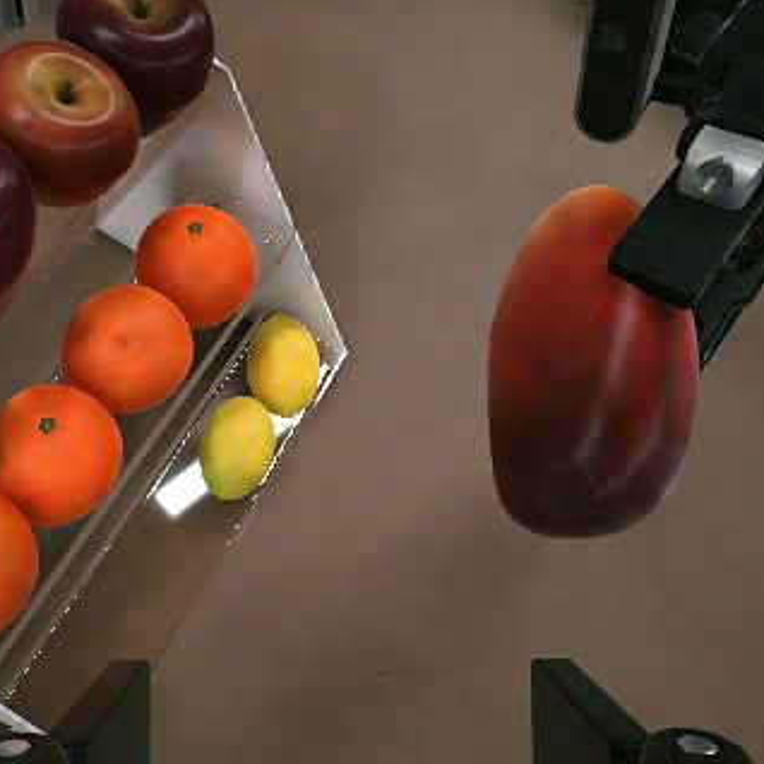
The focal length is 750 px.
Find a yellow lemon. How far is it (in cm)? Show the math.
Location: (251, 455)
Edges: (237, 397), (237, 497)
Span in the image = 497 - 397 = 100 px
Real span: about 7.3 cm
Depth = focal length * real span / span in the image = 750 * 7.3 / 100 = 54.8 cm
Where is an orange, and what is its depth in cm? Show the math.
Location: (142, 330)
Edges: (75, 312), (180, 384)
Span in the image = sqrt((180 - 75)^2 + (384 - 312)^2) = 127 px
Real span: about 7.0 cm
Depth = focal length * real span / span in the image = 750 * 7.0 / 127 = 41.3 cm
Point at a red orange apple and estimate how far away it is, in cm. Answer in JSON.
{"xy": [51, 135], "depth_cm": 34.5}
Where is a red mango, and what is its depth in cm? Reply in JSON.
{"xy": [625, 407], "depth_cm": 16.3}
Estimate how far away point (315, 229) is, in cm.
71.3
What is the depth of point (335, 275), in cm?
69.5
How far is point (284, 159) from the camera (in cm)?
74.1
